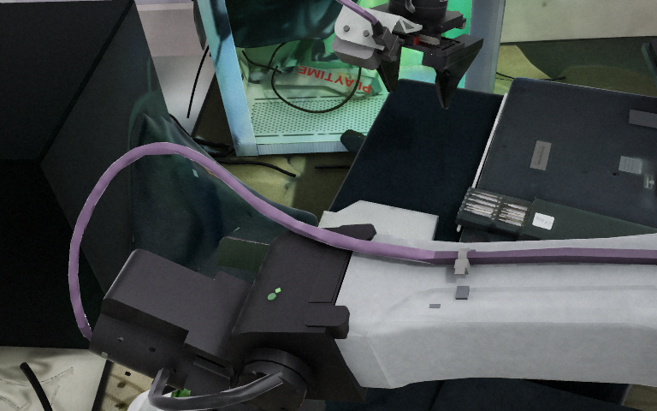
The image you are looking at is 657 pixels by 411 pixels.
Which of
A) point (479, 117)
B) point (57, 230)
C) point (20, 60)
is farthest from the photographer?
point (479, 117)

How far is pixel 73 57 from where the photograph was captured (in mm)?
803

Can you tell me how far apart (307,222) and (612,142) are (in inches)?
16.07

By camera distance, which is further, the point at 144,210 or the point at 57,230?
the point at 144,210

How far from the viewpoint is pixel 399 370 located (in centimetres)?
32.5

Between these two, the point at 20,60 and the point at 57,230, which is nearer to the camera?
the point at 57,230

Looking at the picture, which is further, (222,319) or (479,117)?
(479,117)

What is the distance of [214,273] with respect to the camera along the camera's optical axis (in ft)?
2.937

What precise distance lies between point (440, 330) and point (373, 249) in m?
0.050

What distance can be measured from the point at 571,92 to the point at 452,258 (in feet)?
2.080

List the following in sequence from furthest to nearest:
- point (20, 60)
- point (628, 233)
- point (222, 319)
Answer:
point (20, 60), point (628, 233), point (222, 319)

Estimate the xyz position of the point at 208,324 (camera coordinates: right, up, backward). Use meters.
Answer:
(-0.065, -0.064, -0.378)

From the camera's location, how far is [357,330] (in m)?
0.311

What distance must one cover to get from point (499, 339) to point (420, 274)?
0.044 metres

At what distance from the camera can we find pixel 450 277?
12.14 inches

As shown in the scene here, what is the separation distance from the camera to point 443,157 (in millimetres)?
839

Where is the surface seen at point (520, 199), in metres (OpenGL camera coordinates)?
(0.204, 0.007, -0.745)

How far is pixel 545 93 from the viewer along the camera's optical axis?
0.869 metres

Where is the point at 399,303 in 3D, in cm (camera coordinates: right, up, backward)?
(3.1, -4.3, -30.9)

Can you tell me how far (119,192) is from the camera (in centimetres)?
85.7

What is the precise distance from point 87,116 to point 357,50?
0.331m

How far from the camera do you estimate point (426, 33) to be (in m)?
0.645

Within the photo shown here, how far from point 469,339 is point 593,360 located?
5.1 cm
